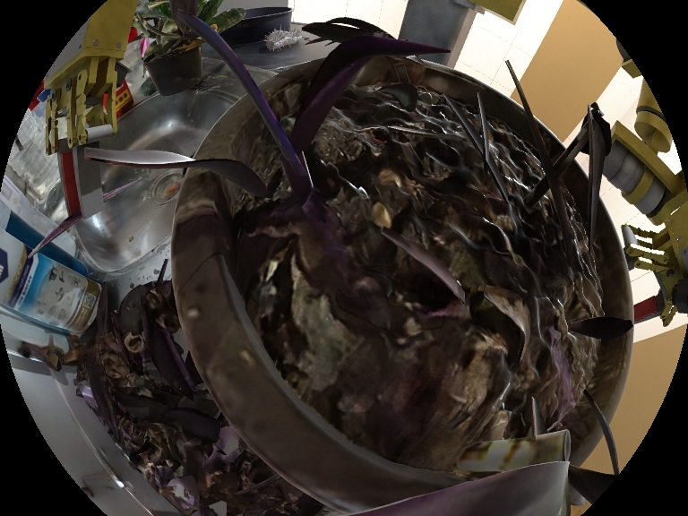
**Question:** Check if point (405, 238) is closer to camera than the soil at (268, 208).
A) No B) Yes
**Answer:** B)

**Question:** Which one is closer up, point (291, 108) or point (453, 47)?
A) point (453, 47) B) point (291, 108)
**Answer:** B)

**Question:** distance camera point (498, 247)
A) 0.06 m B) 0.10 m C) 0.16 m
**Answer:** B)

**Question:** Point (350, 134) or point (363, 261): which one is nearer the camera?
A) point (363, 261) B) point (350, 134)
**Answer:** A)

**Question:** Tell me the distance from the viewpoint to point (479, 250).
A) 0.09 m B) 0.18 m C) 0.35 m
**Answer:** A)

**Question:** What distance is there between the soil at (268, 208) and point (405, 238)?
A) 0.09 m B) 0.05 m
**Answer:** B)

